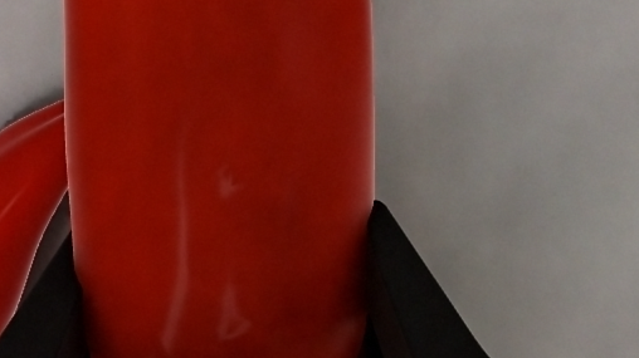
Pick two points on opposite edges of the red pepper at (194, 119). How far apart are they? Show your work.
Real span ≈ 3.9 cm
Opposite edges: (65, 125), (374, 111)
Span in the image = √((374 − 65)² + (125 − 111)²) = 309 px
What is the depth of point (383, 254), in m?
0.103
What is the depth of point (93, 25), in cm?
9.7
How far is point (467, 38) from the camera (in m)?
0.183
